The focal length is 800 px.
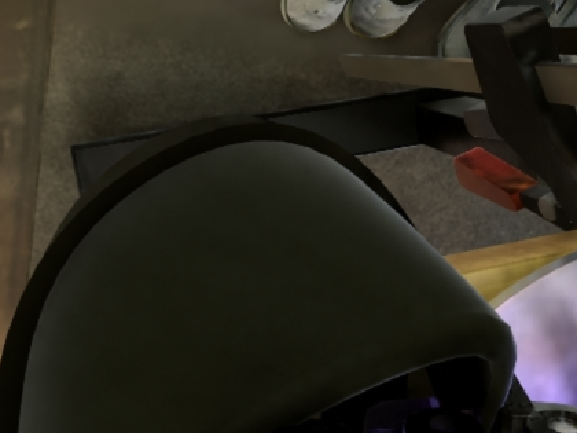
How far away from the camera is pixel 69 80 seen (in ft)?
3.476

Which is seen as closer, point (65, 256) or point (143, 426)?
point (143, 426)

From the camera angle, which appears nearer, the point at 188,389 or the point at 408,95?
the point at 188,389

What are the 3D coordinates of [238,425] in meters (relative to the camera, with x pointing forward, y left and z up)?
(0.121, 0.008, -0.031)

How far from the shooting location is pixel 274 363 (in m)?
0.120

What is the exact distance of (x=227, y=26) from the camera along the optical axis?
1.086 metres

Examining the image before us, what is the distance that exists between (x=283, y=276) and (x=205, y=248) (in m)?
0.017

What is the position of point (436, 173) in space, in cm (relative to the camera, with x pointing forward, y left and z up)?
(120.2, -22.3, 6.4)

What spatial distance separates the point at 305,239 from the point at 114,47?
0.988 metres

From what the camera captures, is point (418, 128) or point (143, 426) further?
point (418, 128)

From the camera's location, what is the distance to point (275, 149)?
6.22 inches

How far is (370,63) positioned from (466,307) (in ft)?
1.380

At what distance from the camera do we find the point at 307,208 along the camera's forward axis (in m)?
0.136

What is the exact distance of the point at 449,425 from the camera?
0.119 m

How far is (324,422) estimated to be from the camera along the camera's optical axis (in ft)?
0.391

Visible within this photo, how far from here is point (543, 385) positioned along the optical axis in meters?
0.290

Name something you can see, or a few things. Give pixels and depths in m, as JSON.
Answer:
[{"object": "white shoe", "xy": [302, 2], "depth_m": 1.024}, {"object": "black clamp", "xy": [500, 68], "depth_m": 0.333}]

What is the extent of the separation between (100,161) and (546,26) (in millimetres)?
794
